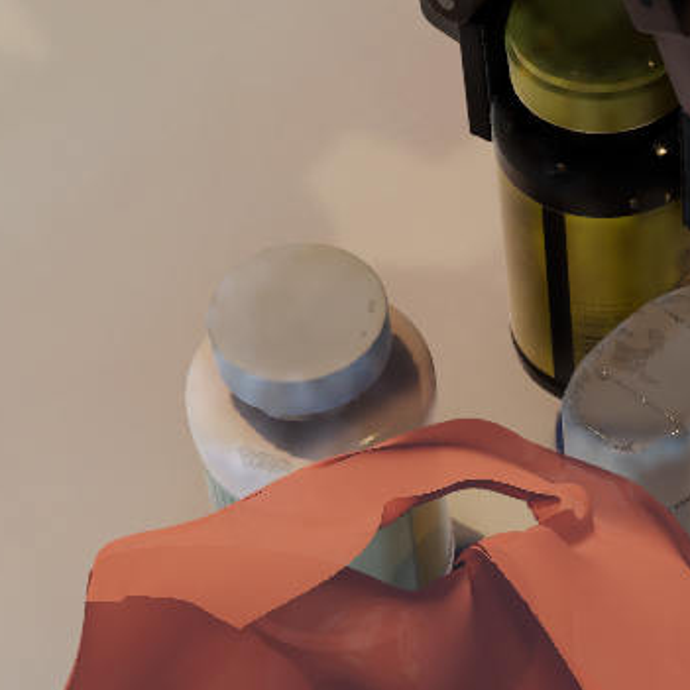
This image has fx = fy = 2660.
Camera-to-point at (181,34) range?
I'd say 755 mm.

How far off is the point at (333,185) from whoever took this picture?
The point at (333,185) sits about 714 mm away.

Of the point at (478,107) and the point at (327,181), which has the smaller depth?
The point at (478,107) is nearer.

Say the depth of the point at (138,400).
675 mm from the camera.

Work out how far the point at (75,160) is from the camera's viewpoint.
729 mm from the camera.

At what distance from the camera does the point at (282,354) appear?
Around 556 mm.

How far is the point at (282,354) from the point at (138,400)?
~126 mm

